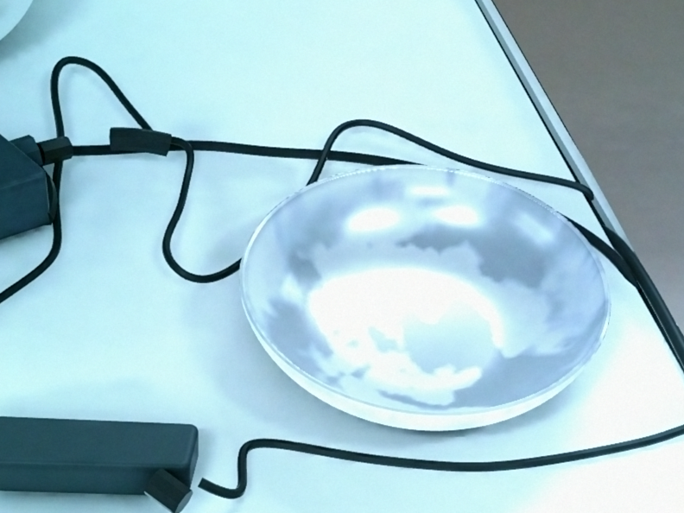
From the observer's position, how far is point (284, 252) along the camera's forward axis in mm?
639

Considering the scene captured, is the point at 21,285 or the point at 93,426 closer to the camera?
the point at 93,426

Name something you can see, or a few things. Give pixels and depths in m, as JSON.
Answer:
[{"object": "small adapter", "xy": [175, 446], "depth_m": 0.561}]

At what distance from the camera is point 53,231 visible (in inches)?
26.36

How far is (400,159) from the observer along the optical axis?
2.389ft

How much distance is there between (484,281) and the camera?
0.652 metres

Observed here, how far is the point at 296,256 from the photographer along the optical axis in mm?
643

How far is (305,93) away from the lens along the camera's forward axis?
0.765 metres

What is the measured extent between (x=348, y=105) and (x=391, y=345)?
17.6cm

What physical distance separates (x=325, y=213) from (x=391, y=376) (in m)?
0.085

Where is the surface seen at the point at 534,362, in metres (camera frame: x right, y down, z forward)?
(0.078, 0.043, 0.613)

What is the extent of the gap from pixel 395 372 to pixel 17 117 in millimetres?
246

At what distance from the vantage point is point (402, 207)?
66.6 cm

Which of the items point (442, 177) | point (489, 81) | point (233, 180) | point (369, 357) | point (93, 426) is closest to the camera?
point (93, 426)

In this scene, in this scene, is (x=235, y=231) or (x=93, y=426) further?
(x=235, y=231)

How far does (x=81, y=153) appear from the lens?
0.714 meters

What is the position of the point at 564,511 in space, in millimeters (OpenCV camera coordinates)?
(84, 96, 570)

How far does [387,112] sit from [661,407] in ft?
0.730
